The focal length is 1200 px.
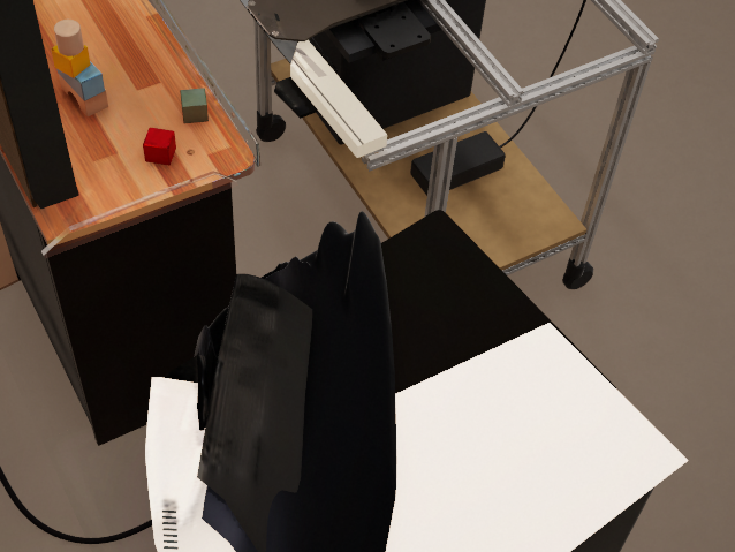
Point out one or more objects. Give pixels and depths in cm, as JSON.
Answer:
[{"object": "green block", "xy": [195, 114], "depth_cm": 141.1}, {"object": "red block", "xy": [158, 145], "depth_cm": 135.9}, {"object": "wooden arch block", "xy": [98, 104], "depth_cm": 141.6}, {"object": "cylinder", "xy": [67, 29], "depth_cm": 133.6}, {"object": "yellow block", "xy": [60, 63], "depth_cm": 136.8}]

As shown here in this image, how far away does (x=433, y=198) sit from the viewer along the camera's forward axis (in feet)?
5.102

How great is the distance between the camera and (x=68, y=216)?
1.329m

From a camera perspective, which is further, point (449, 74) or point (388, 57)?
point (449, 74)

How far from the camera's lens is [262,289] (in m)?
1.289

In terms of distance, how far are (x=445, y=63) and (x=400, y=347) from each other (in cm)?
71.7

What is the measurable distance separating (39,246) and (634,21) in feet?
2.645

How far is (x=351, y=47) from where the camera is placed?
1.528 meters

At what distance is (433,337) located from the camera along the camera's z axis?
131.8 cm

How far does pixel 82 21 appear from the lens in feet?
4.980

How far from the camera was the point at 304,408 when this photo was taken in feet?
3.999

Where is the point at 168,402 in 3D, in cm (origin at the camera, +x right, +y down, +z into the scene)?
(-20.7, 13.2, 124.7)

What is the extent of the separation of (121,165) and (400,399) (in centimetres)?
42.4

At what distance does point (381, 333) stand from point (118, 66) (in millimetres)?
488

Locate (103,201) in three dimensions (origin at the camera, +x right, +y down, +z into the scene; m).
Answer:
(-0.297, -0.084, 1.344)

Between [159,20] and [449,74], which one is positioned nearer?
[159,20]

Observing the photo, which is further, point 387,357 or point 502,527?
point 387,357

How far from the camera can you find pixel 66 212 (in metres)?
1.332
